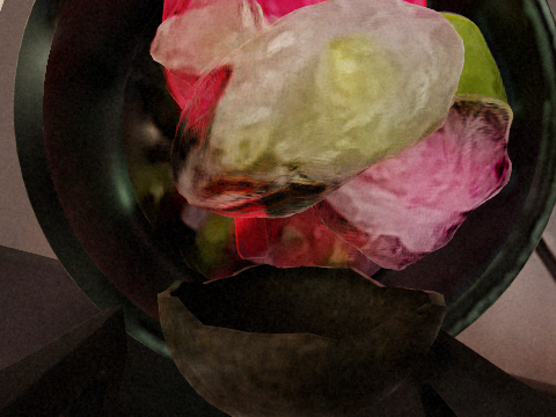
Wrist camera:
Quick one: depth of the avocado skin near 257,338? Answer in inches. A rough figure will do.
Somewhere near 3 inches.
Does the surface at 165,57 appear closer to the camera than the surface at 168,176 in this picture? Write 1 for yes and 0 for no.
1
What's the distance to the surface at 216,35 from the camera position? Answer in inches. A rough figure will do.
About 8 inches.
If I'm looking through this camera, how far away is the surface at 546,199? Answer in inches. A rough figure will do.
About 8 inches.
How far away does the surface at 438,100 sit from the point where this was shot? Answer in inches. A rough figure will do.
7 inches, roughly.
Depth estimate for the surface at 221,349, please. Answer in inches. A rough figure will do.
Approximately 3 inches.
